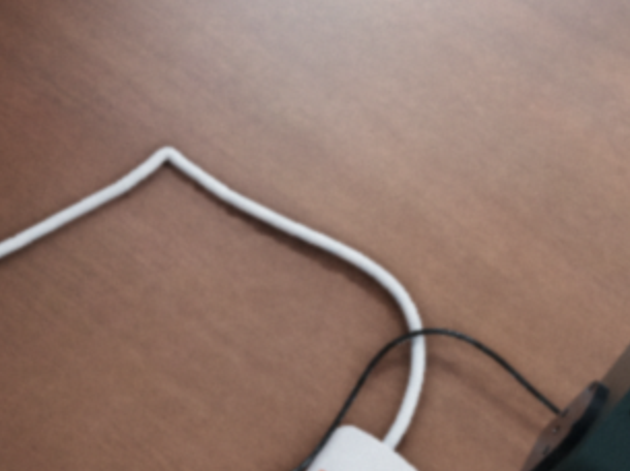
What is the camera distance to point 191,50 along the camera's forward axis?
0.82 metres

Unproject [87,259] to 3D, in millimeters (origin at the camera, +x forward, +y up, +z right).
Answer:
(790, -17, -160)

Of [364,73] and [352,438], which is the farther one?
[364,73]

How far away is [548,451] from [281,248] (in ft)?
1.20

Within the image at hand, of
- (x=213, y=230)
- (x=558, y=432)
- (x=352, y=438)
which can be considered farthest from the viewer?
(x=213, y=230)

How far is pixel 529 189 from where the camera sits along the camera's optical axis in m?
0.81

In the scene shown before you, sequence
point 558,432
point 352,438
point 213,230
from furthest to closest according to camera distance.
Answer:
point 213,230 > point 352,438 > point 558,432

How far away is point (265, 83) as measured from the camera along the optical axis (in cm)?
82.0

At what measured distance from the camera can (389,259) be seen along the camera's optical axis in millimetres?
794

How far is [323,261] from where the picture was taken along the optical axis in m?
0.79

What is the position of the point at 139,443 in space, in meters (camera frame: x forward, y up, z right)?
(0.764, -0.140, -0.119)

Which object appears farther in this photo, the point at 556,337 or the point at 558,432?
the point at 556,337

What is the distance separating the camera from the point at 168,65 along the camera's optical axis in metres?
0.82

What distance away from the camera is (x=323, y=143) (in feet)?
2.66

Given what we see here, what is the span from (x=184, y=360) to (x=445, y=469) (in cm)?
18.9

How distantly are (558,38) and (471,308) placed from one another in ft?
0.69

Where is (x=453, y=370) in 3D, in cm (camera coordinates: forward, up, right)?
(77.9, -9.2, 9.3)

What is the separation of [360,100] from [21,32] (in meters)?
0.26

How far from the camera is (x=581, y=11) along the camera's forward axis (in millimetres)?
837

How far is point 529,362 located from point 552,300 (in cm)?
4.6

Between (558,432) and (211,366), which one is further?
(211,366)

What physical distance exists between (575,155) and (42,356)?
1.308 ft

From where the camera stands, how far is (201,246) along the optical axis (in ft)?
2.60
